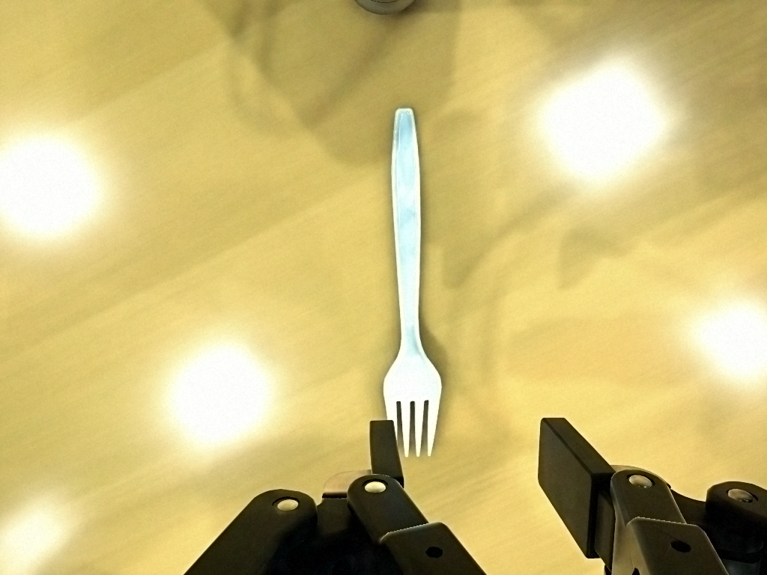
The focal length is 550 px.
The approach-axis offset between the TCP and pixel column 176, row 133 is 92 millimeters.
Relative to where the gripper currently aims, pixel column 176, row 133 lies 108 millimeters to the left and 100 millimeters up.
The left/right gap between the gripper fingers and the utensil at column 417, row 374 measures 6 millimeters to the left.
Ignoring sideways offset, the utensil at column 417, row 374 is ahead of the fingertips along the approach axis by 76 millimeters.
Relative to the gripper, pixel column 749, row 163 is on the right.
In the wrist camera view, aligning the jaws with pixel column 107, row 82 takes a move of 136 millimeters to the left and 120 millimeters up.
